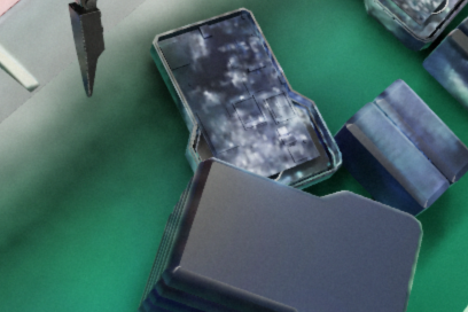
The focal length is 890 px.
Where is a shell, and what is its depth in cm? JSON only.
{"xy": [366, 274], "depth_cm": 52.3}
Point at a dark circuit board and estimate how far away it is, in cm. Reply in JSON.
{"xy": [257, 100], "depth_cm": 65.7}
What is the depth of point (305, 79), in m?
0.697
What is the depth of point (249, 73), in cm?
66.3
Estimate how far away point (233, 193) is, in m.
0.519
